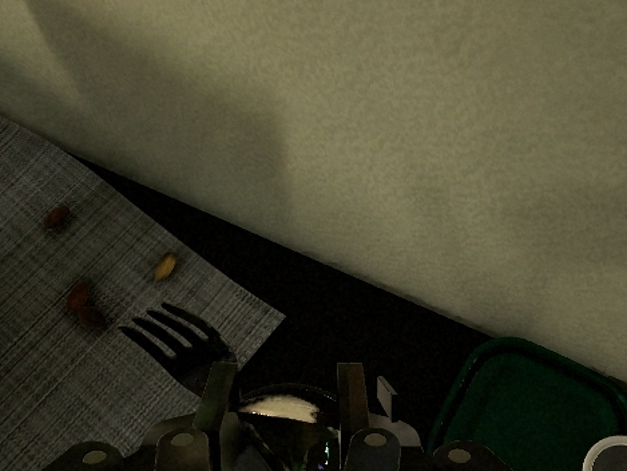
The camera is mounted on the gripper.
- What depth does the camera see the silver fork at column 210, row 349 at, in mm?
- Approximately 250 millimetres.
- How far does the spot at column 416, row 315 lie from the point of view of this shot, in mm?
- Approximately 396 millimetres.
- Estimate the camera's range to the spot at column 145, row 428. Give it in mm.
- Approximately 375 millimetres.
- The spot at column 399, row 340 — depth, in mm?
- Approximately 389 millimetres.
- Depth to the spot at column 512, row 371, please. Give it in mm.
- Approximately 372 millimetres.
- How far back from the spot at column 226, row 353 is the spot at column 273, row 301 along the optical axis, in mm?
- Approximately 155 millimetres.
